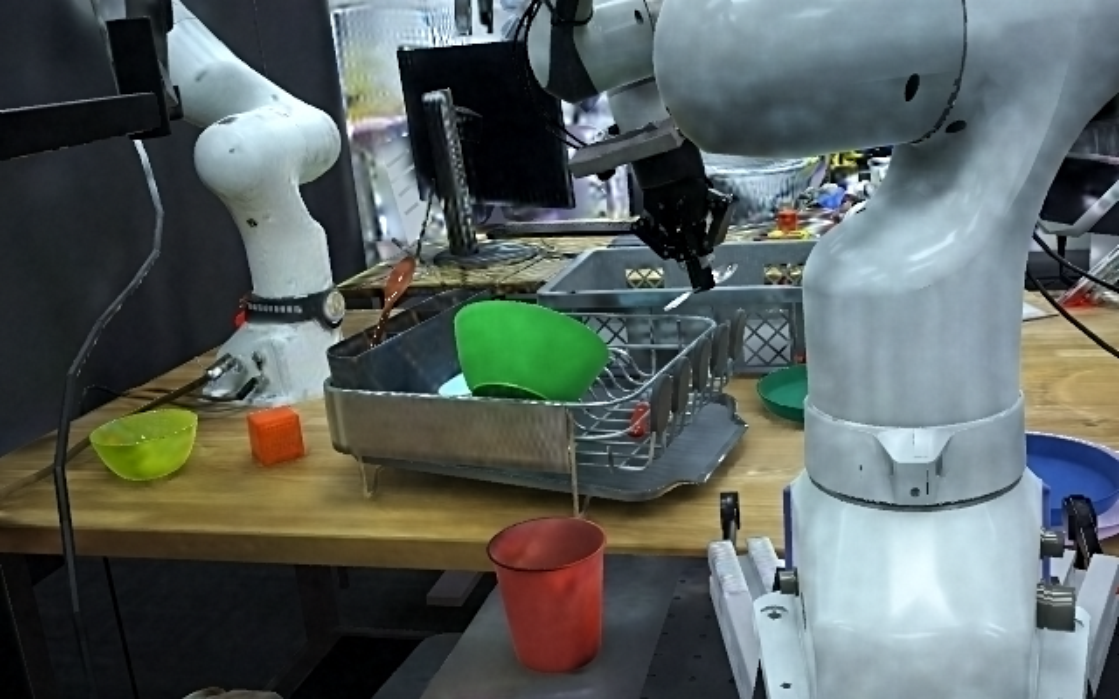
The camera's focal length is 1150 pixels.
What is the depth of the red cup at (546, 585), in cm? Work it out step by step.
True size ≈ 10.5 cm
Opposite edges: (546, 517), (546, 672)
Apparent size = 672 − 517 = 155 px
Distance = focal length × true size ÷ apparent size = 1150 × 10.5 ÷ 155 = 77.9 cm
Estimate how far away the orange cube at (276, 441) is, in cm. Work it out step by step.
True size ≈ 6.6 cm
Opposite edges: (269, 408), (281, 461)
Apparent size = √((281 − 269)² + (461 − 408)²) = 54 px
Distance = focal length × true size ÷ apparent size = 1150 × 6.6 ÷ 54 = 140.6 cm
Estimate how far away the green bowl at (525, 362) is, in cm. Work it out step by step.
True size ≈ 14.9 cm
Opposite edges: (456, 346), (609, 355)
Apparent size = √((609 − 456)² + (355 − 346)²) = 153 px
Distance = focal length × true size ÷ apparent size = 1150 × 14.9 ÷ 153 = 112.0 cm
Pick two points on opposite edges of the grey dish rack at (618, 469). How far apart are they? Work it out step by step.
True size ≈ 45.5 cm
Opposite edges: (329, 423), (737, 410)
Apparent size = √((737 − 329)² + (423 − 410)²) = 408 px
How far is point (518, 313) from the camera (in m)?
1.07
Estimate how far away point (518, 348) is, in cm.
106.8
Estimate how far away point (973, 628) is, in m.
0.54
